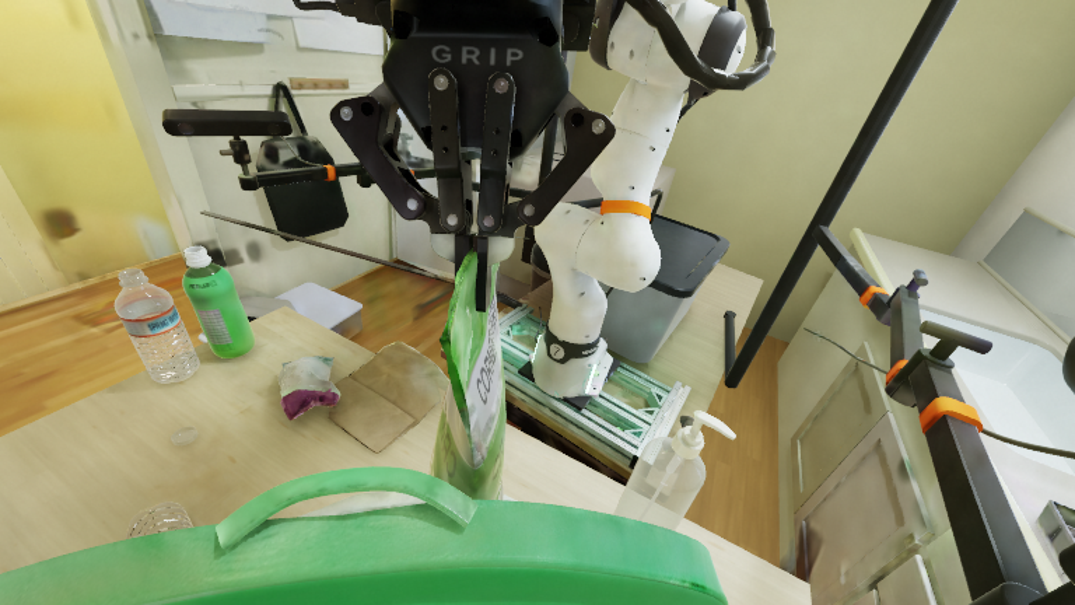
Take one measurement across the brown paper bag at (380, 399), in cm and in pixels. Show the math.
Actual size ~ 20.7 cm
Opposite edges: (347, 433), (424, 355)
Apparent size = sqrt((424 - 347)**2 + (433 - 355)**2) = 110 px
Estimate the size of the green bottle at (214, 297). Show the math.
Actual size ~ 20.3 cm
Opposite edges: (191, 246), (240, 356)
Apparent size = sqrt((240 - 191)**2 + (356 - 246)**2) = 120 px
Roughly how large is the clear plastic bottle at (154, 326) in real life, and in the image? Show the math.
Actual size ~ 19.2 cm
Opposite edges: (125, 270), (183, 380)
Apparent size = sqrt((183 - 125)**2 + (380 - 270)**2) = 124 px
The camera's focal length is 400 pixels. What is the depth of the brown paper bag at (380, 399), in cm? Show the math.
Distance from the camera = focal length * actual size / apparent size = 400 * 20.7 / 110 = 75.3 cm
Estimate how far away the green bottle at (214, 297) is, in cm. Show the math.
Distance from the camera = focal length * actual size / apparent size = 400 * 20.3 / 120 = 67.7 cm
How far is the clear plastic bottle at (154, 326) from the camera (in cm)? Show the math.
Distance from the camera = focal length * actual size / apparent size = 400 * 19.2 / 124 = 61.9 cm
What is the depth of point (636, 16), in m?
0.529
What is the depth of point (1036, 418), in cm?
121.4
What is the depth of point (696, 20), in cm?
51.3
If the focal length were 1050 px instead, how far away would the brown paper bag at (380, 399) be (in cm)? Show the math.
Distance from the camera = focal length * actual size / apparent size = 1050 * 20.7 / 110 = 197.6 cm
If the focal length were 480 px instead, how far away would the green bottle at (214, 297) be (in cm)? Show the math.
Distance from the camera = focal length * actual size / apparent size = 480 * 20.3 / 120 = 81.2 cm
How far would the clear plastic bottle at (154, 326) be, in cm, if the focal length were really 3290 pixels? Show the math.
Distance from the camera = focal length * actual size / apparent size = 3290 * 19.2 / 124 = 509.4 cm
